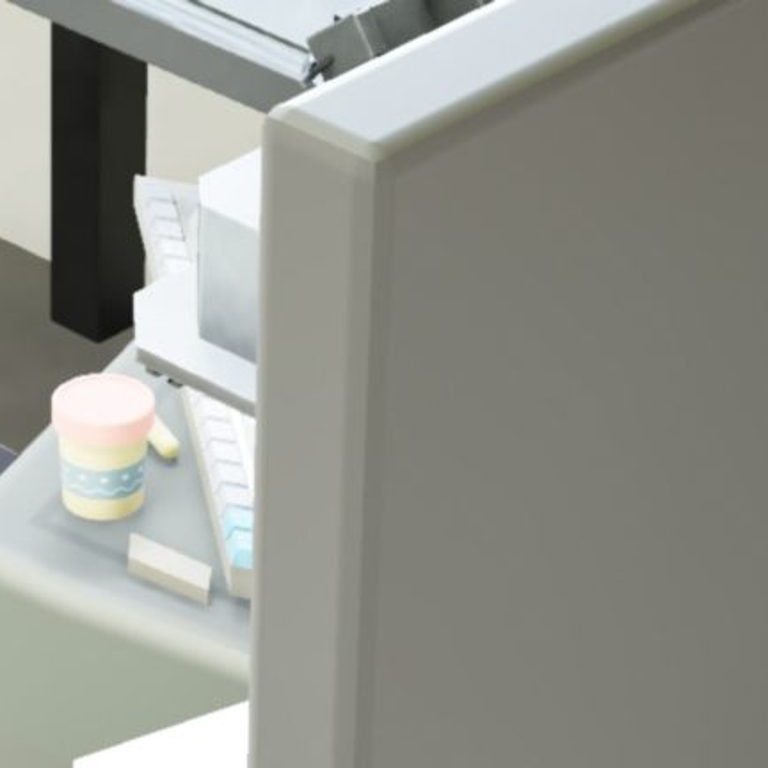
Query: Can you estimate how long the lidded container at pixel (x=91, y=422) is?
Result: 0.2 ft
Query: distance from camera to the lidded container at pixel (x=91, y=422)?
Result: 7.6 ft
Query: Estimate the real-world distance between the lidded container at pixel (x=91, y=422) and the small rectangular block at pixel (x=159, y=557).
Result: 0.2 ft
